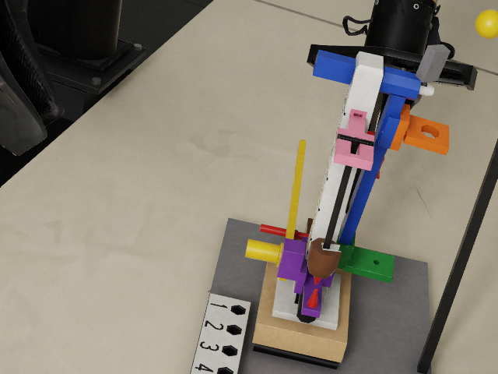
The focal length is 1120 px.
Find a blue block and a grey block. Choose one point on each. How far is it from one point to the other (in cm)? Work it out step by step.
Blue block: pixel (327, 67), depth ~ 80.0 cm
Grey block: pixel (439, 52), depth ~ 78.4 cm
Gap across the image ~ 7.8 cm
Depth gap = 80.0 - 78.4 = 1.6 cm
Straight-line distance = sqrt(gap across the image**2 + depth gap**2) = sqrt(7.8**2 + 1.6**2) = 8.0 cm
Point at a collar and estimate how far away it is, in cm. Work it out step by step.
Location: (298, 270)
Edges: (284, 241), (321, 298)
Size in pixels = sqrt((321 - 284)**2 + (298 - 241)**2) = 68 px
Physical size ~ 5.3 cm
Distance from the camera = focal length * physical size / size in pixels = 1120 * 5.3 / 68 = 87.3 cm
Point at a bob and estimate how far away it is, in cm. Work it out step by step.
Location: (320, 259)
Edges: (307, 254), (338, 262)
Size in pixels = sqrt((338 - 307)**2 + (262 - 254)**2) = 32 px
Physical size ~ 2.4 cm
Distance from the camera = focal length * physical size / size in pixels = 1120 * 2.4 / 32 = 84.0 cm
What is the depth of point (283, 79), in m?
1.329
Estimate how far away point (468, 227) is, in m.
0.830
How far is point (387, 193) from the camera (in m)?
1.152
